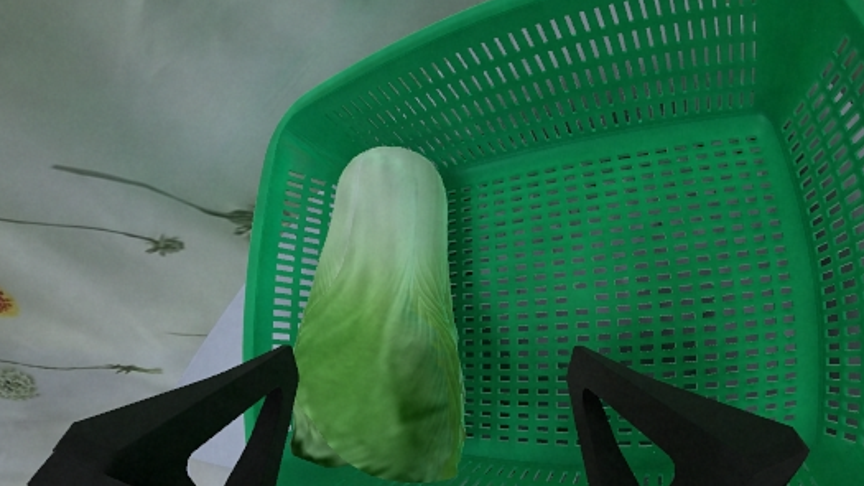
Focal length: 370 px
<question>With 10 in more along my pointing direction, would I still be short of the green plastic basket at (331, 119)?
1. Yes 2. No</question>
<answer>2</answer>
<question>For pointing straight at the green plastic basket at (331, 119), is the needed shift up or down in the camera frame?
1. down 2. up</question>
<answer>2</answer>
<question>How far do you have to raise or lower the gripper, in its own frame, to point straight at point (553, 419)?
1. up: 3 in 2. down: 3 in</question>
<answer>2</answer>
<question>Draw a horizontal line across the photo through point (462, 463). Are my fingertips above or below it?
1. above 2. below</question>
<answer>1</answer>
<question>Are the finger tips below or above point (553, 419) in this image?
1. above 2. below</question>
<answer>1</answer>
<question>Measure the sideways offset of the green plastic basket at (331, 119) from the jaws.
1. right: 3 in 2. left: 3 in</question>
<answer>2</answer>
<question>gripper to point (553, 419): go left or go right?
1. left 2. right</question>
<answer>2</answer>
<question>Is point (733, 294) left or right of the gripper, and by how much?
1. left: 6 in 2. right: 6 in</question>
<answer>2</answer>
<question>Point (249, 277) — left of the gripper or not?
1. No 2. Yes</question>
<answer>2</answer>
